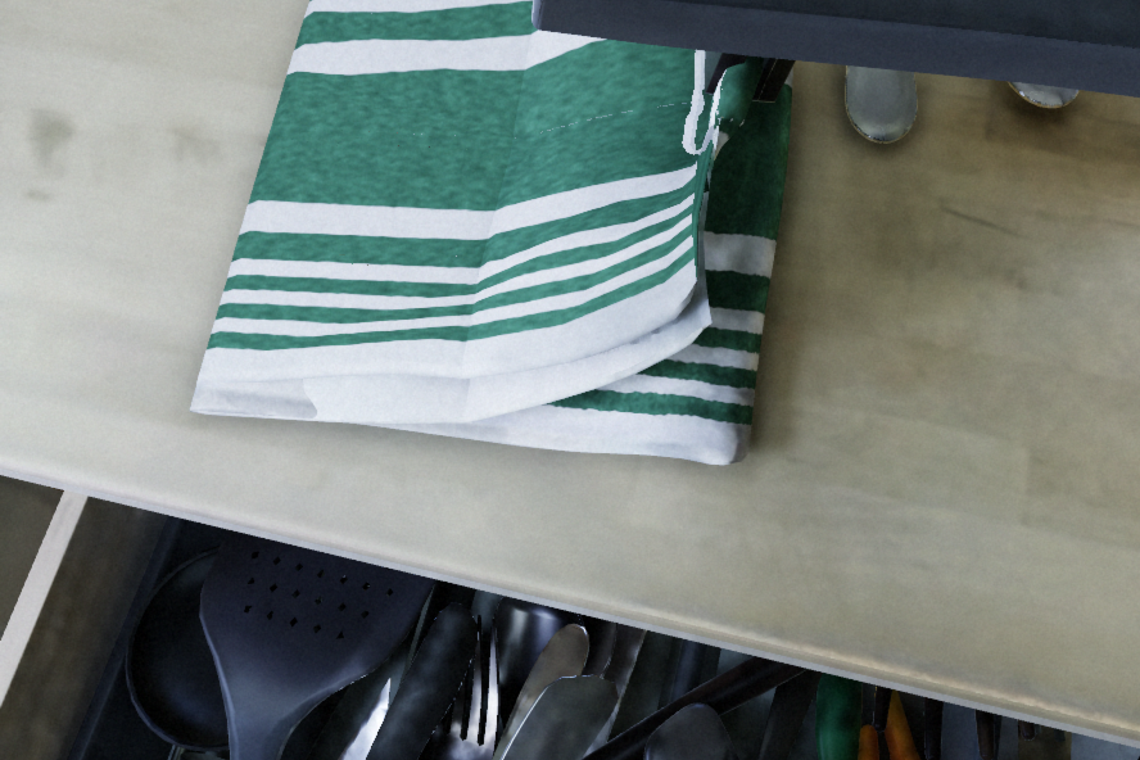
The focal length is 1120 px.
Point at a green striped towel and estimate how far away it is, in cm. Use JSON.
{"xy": [582, 274], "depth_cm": 29.5}
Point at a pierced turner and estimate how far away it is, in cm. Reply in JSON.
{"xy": [253, 675], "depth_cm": 41.5}
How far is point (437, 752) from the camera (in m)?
0.457
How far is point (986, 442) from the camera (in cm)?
30.9
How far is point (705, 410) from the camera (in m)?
0.312
